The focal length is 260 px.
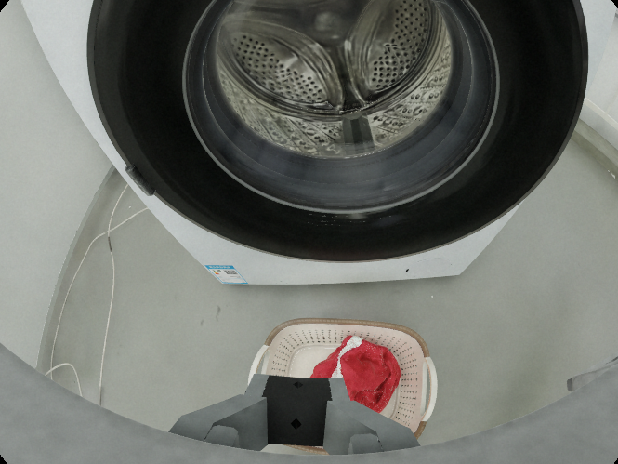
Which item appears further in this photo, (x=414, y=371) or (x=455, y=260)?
(x=455, y=260)

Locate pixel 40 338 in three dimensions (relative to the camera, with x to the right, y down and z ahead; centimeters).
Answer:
(-90.6, 35.8, 49.5)

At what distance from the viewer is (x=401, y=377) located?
1.582 feet

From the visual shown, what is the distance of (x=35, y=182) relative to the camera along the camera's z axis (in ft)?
1.718

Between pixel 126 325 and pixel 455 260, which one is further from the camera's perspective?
pixel 126 325

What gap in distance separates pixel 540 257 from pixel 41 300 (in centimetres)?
162.6

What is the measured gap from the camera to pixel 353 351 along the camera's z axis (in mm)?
454

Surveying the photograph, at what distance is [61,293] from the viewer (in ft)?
2.263

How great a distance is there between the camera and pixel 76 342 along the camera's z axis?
58.3 cm

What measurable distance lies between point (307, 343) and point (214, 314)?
25.1 centimetres

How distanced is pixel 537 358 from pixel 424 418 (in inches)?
16.77

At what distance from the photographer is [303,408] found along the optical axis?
0.197ft

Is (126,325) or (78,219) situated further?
(78,219)

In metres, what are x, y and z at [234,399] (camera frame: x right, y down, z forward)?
(-0.019, 0.043, 0.056)

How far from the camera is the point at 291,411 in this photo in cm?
6.0

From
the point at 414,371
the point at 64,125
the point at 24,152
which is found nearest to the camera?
the point at 414,371

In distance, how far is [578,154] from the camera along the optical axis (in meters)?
0.807

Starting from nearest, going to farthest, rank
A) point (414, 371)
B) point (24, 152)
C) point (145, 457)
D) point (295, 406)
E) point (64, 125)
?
1. point (145, 457)
2. point (295, 406)
3. point (414, 371)
4. point (24, 152)
5. point (64, 125)

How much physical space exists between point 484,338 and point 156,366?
838mm

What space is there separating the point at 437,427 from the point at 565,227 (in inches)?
31.70

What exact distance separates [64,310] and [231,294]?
73.1 centimetres

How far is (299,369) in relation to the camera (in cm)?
52.4

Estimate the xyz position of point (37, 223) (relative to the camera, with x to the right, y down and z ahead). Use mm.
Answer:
(-908, -30, 541)
